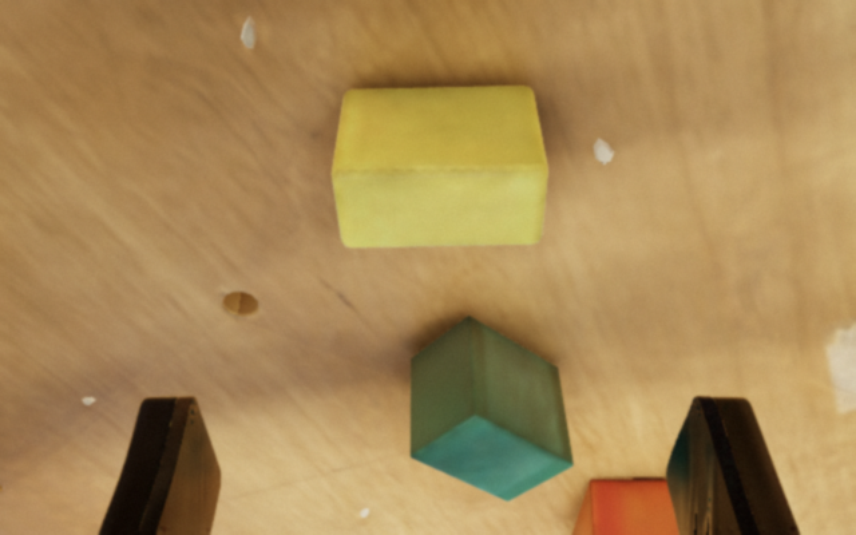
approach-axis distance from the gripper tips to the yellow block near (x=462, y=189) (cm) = 3.6
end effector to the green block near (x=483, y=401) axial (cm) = 4.0
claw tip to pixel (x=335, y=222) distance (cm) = 7.4
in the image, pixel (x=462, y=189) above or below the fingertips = above
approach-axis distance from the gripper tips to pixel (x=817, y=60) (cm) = 6.6
